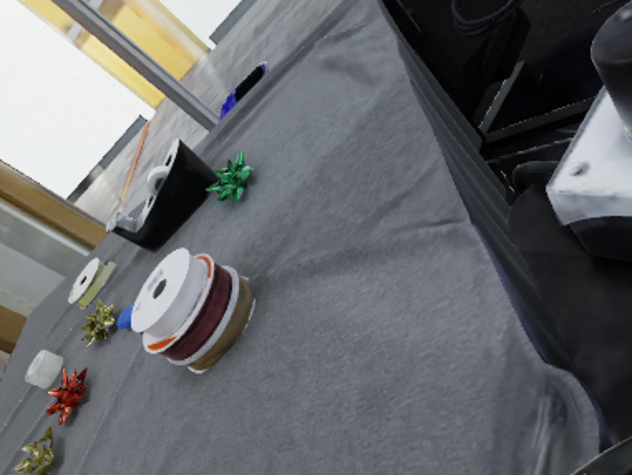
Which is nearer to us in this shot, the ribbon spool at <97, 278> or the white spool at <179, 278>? The white spool
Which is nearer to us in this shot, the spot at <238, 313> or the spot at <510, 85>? The spot at <238, 313>
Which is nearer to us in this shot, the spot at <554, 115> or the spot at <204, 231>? The spot at <204, 231>
